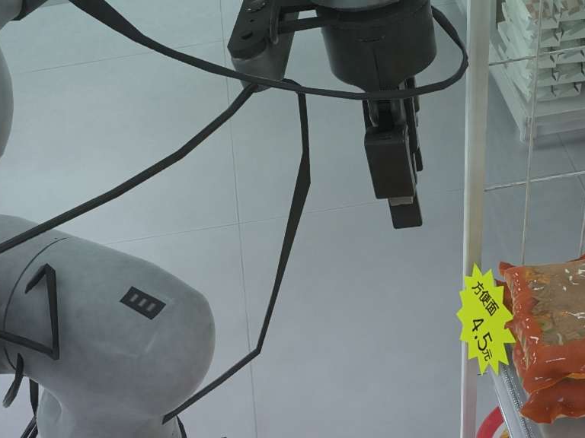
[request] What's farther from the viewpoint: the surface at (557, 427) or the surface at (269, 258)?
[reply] surface at (269, 258)
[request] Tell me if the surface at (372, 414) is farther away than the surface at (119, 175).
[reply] No.
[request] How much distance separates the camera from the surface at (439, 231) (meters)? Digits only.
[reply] 2.11
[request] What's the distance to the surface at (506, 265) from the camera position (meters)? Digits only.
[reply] 0.80
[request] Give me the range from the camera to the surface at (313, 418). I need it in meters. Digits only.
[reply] 1.79
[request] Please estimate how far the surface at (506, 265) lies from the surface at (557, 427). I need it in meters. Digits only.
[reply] 0.14
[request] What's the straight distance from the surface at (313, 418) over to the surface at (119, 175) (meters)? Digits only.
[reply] 0.92
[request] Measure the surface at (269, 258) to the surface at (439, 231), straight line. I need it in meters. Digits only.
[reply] 0.39
